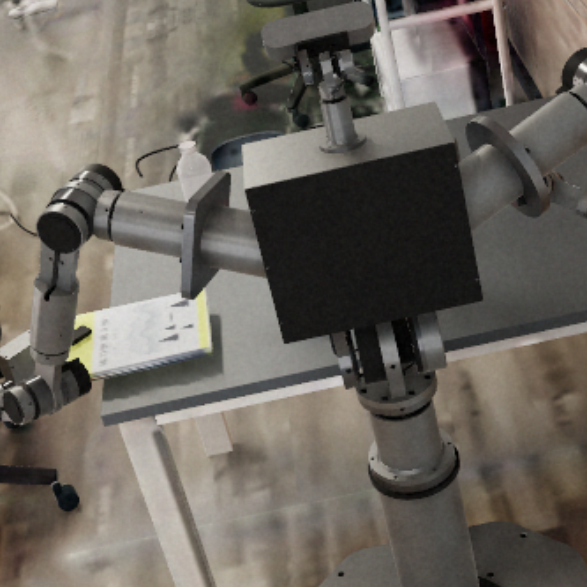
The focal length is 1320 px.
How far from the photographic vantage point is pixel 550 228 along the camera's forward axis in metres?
2.48

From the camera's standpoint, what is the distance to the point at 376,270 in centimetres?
182.4

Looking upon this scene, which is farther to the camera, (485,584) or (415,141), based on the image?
(485,584)

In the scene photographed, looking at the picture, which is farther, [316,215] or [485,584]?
[485,584]

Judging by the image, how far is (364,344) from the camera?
1.93 metres

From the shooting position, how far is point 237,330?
242.1cm

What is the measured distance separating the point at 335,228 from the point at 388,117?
201 mm

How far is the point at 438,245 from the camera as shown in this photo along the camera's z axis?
181.2 cm

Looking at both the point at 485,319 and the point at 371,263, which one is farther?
the point at 485,319

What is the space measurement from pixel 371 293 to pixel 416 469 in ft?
1.15

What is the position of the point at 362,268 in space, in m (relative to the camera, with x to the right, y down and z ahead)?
(0.095, -0.034, 1.821)

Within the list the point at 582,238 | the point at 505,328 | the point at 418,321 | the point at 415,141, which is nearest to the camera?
the point at 415,141

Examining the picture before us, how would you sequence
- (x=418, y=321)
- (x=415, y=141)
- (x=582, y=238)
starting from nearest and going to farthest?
1. (x=415, y=141)
2. (x=418, y=321)
3. (x=582, y=238)

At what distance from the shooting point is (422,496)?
2.05m

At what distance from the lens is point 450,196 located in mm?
1779

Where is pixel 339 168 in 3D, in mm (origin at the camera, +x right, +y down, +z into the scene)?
(61, -167, 1752)

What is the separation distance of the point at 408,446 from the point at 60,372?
1.787 ft

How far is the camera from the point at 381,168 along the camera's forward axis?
175.4cm

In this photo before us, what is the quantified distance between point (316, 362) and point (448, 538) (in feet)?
1.25

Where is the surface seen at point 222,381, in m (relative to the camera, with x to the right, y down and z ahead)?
(-0.122, 0.152, 2.301)

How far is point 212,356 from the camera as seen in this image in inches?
93.26

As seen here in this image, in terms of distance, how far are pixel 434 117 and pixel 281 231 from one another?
27.4 centimetres

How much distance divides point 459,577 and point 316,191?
0.76 metres
